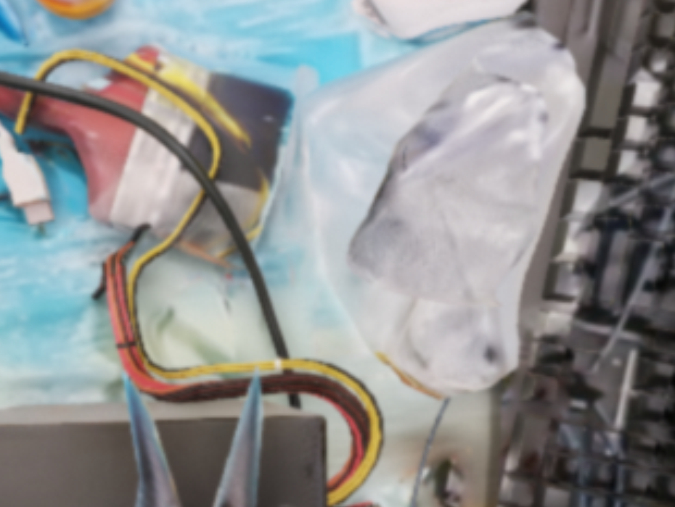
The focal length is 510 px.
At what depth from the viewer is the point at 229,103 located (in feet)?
1.043

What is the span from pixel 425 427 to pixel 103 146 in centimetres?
25.4

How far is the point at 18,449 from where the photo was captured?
11.9 centimetres

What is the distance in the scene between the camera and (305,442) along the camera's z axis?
14.4cm

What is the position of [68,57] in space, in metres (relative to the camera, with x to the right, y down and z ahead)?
(-0.149, -0.096, 0.284)

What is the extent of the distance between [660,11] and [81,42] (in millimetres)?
329

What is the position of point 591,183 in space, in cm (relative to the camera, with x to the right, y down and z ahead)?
(13.2, -2.5, 34.4)

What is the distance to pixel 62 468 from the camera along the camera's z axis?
0.121 meters

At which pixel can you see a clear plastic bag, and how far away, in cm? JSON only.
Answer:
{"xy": [432, 203], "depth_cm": 21.3}

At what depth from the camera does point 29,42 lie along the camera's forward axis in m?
0.306

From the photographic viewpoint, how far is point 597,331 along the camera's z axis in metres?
0.331

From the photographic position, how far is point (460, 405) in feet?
1.075

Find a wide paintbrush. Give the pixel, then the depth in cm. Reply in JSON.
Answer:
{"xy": [249, 120], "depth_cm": 31.9}

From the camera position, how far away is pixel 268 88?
0.329 metres
